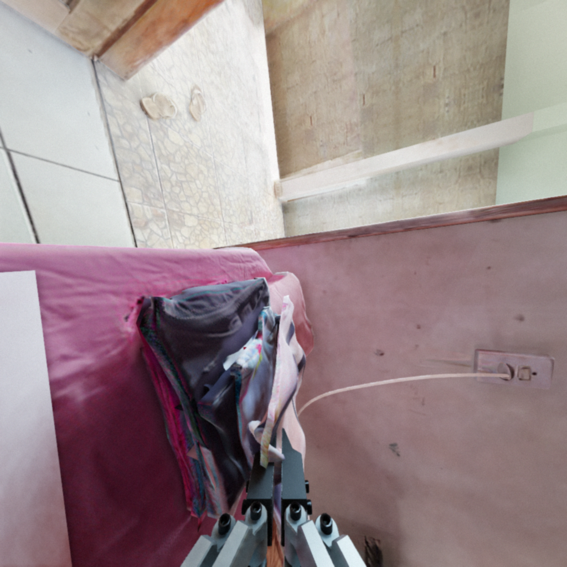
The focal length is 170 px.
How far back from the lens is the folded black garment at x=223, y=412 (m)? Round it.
approximately 0.15 meters
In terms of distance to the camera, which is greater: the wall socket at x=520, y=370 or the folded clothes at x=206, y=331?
the wall socket
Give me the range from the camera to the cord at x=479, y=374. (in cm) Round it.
approximately 36 centimeters
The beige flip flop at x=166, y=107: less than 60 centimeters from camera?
no
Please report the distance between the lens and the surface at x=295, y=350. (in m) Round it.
approximately 0.28 meters
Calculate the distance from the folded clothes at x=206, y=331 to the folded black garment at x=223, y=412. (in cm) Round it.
approximately 7 centimeters
